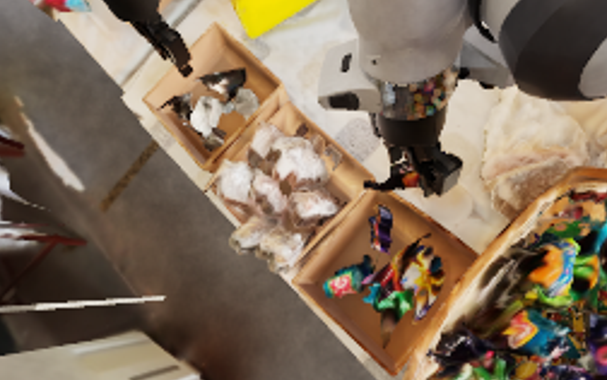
Determine the distance from the crumpled multicolored scrap at (427, 270) to the spot at pixel (350, 68). [cm] A rough figure will do.
Answer: My estimate is 37cm.
Determine the distance from the spot at pixel (273, 183) to the spot at pixel (413, 335). [cm] A rough figure will do.
Answer: My estimate is 36cm.
Determine the distance from the spot at pixel (528, 275) to the spot at pixel (268, 232). [cm] A rough figure will do.
Answer: My estimate is 42cm.
Determine the distance from the spot at pixel (543, 63) to the spot at pixel (425, 97). [cm] A rough figure will do.
Answer: My estimate is 11cm.
What's the camera depth reading for the crumpled multicolored scrap at (427, 270) (cm)? A rough figure will do.
Answer: Roughly 56cm from the viewpoint.
